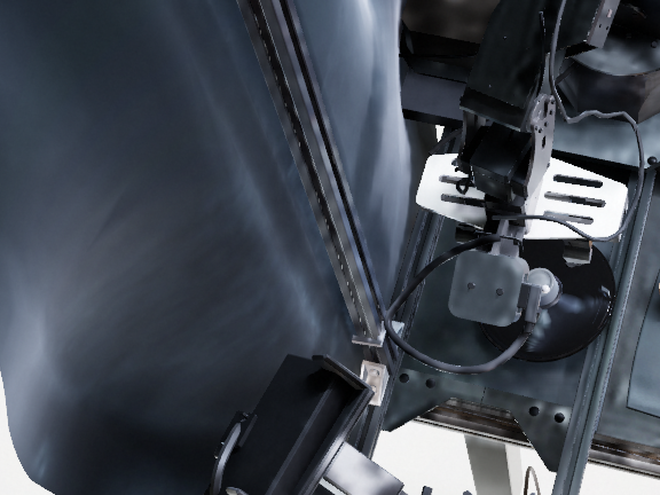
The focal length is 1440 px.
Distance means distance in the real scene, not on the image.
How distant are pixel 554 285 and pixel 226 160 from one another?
0.444 metres

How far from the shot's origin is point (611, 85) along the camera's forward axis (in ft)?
3.866

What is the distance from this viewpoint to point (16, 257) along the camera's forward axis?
668 millimetres

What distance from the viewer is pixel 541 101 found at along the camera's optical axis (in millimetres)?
925

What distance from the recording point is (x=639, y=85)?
1172mm

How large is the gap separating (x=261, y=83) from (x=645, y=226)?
1.674 feet

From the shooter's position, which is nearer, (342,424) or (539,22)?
(342,424)

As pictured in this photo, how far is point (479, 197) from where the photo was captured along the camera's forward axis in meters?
1.046

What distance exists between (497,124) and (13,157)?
44.2 cm

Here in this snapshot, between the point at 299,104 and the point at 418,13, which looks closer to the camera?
the point at 299,104

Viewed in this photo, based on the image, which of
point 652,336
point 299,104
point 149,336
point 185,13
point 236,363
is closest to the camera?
point 185,13

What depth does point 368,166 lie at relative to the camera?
40.93 inches

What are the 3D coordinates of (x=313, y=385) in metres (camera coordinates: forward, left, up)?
(0.818, 0.009, -0.078)

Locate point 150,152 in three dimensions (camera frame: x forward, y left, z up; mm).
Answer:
(732, 91, 48)

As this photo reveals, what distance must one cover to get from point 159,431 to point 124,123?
1.165 ft

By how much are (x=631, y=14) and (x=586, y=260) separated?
225 mm

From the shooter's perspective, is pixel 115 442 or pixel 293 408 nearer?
pixel 293 408

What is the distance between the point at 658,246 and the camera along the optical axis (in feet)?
3.984

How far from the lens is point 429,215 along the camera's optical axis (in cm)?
124.3

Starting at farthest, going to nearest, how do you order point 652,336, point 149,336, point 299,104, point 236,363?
point 652,336 → point 236,363 → point 149,336 → point 299,104

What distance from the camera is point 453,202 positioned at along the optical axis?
106.5 centimetres

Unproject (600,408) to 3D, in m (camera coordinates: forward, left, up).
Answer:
(1.164, -0.219, -0.130)

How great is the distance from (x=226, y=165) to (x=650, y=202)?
539 millimetres
